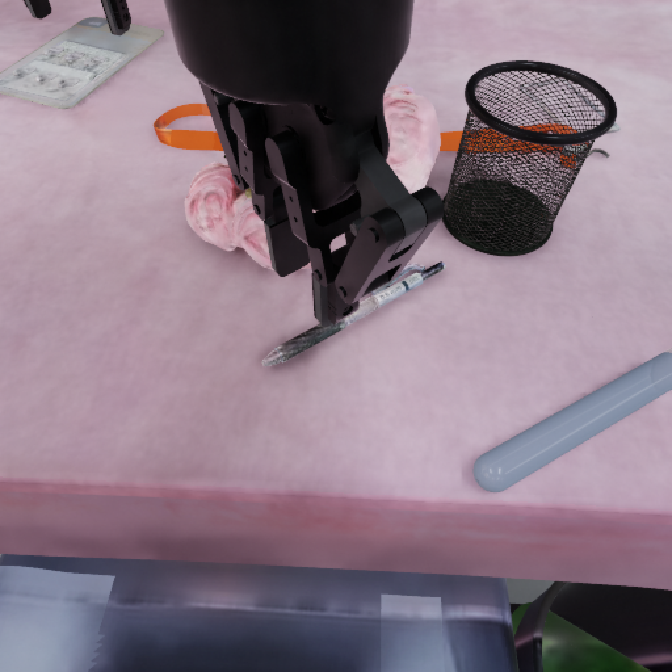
real distance pixel (x=20, y=453) to the black mesh pen holder at (x=486, y=223) (centimetres) = 33.4
the orange lanyard at (x=193, y=142) range from camera (centimetres) = 42.0
the black mesh pen holder at (x=486, y=223) farther than the blue-grey tube at (x=516, y=453) by (centimetres) = 12.3
measured distance the orange lanyard at (x=193, y=142) to the blue-grey tube at (x=516, y=453) (centimetres) = 35.3
pixel (x=277, y=490) vs pixel (x=226, y=252) closest = pixel (x=277, y=490)
pixel (x=221, y=320) → pixel (x=226, y=252) length (centimetres) = 6.1
greater camera distance (pixel (x=383, y=377), pixel (x=635, y=209)) = pixel (x=635, y=209)
sensor-to-pixel (x=221, y=320) distance (centimetres) = 31.5
